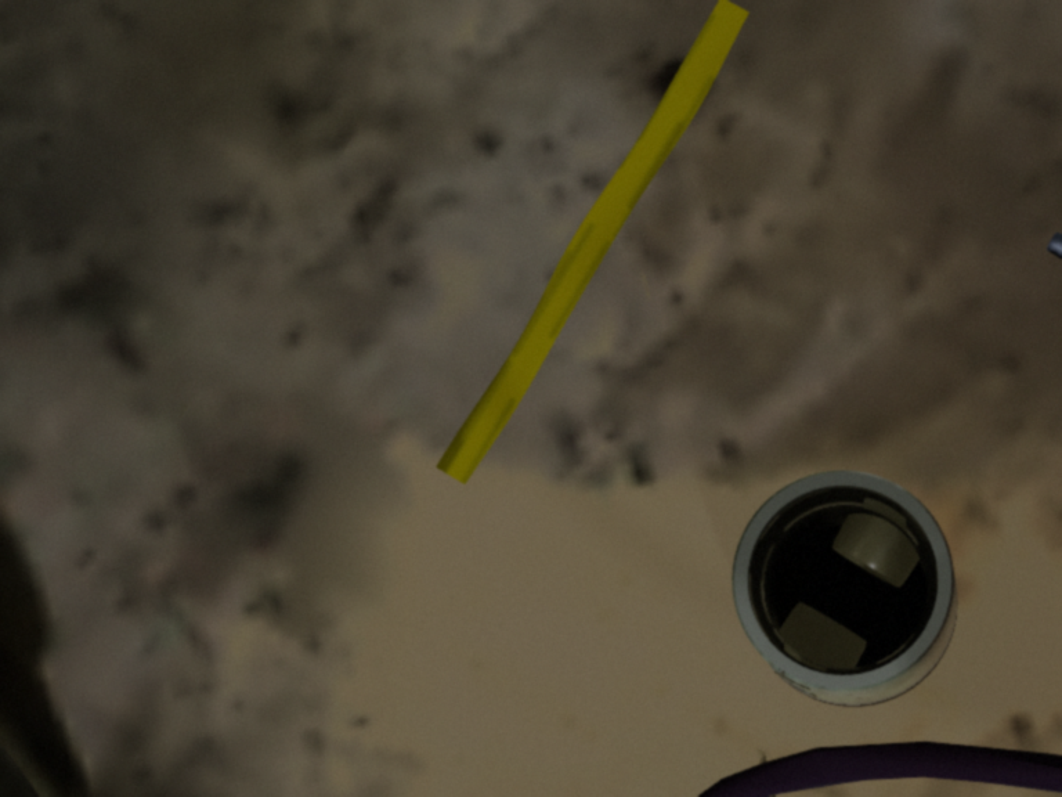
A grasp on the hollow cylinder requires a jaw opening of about 6.0cm.
